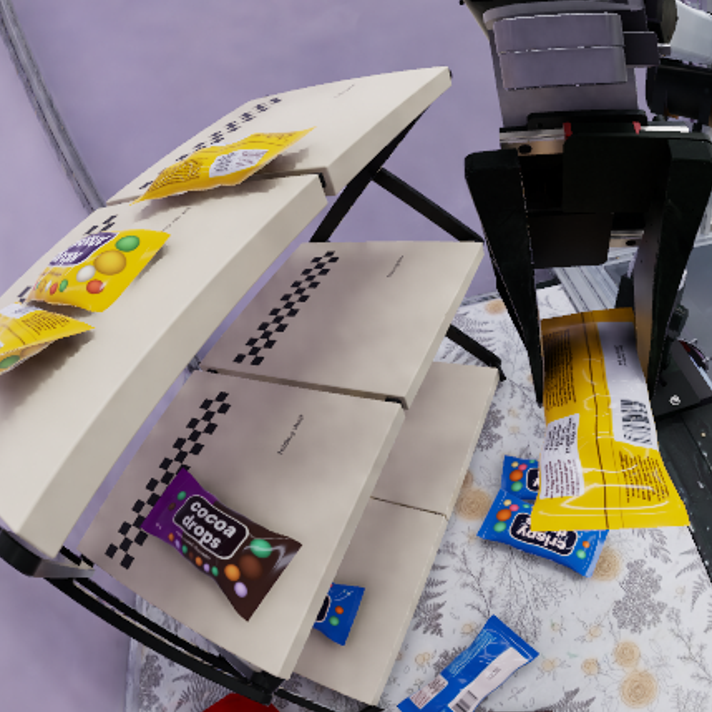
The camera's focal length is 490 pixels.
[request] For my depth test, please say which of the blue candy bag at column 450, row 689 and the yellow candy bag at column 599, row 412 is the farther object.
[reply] The blue candy bag sits farther back.
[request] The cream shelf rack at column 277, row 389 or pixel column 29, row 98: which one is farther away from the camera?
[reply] Pixel column 29, row 98 is the more distant one.
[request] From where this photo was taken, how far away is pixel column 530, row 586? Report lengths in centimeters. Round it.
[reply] Pixel column 530, row 586 sits about 47 centimetres away.
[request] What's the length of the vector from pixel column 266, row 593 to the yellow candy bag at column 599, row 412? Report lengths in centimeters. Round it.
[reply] ~25 centimetres
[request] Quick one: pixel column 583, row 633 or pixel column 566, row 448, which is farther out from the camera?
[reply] Pixel column 583, row 633.
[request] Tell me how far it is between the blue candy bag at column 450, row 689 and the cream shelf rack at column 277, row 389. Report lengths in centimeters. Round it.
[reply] It's about 34 centimetres.
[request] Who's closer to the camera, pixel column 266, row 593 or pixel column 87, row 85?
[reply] Pixel column 266, row 593 is closer to the camera.
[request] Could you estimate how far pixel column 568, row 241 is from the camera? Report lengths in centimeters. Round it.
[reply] Somewhere near 23 centimetres.
